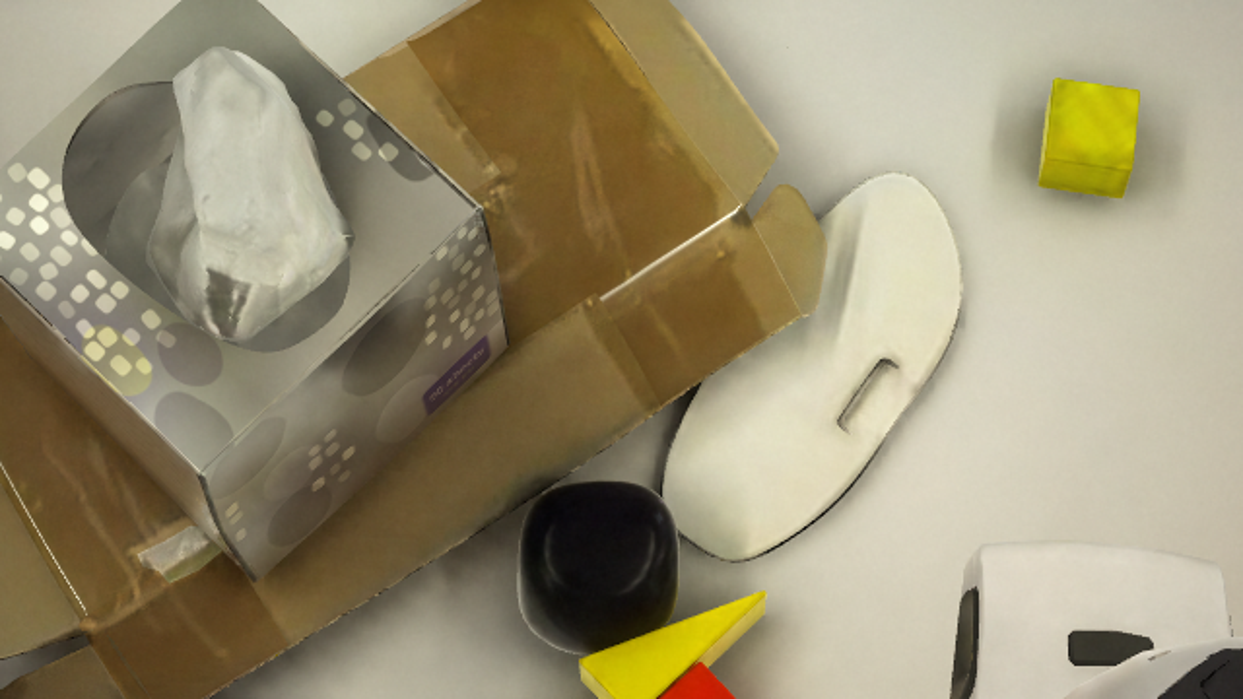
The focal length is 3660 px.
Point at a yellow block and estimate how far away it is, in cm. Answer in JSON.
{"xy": [1086, 109], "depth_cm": 122.6}
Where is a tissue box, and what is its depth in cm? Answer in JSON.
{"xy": [300, 257], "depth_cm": 103.9}
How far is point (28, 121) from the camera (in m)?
1.261
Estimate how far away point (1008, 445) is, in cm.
122.2
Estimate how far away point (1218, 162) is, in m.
1.252
